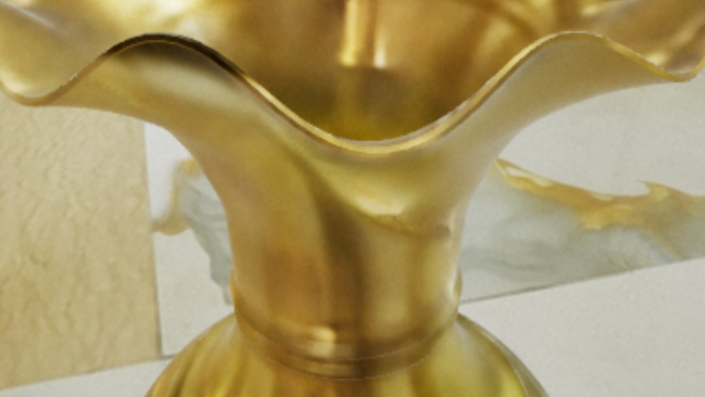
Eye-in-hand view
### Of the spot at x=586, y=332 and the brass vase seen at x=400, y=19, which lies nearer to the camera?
The closer one is the brass vase seen at x=400, y=19.

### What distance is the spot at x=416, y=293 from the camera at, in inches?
About 5.2 inches from the camera.

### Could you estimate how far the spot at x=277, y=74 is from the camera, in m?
0.154 metres from the camera.

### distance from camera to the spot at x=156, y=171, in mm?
The depth is 675 millimetres.

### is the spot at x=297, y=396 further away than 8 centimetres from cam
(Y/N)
Y

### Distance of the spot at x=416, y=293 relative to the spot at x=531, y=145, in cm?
I get 60.3 centimetres.

